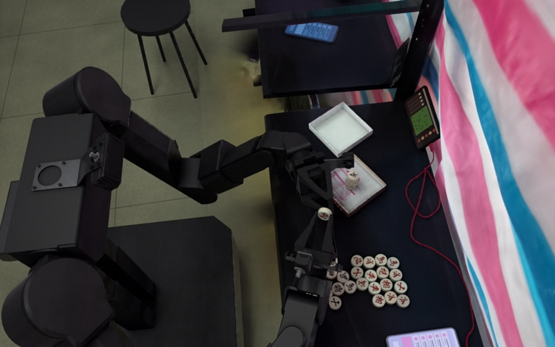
The range from the camera to point (14, 269) is 72.0 inches.
The white box lid located at (340, 126) is at a depth of 47.1 inches.
When the black phone located at (429, 120) and point (12, 217) are compared by distance to the camera, the closer is point (12, 217).
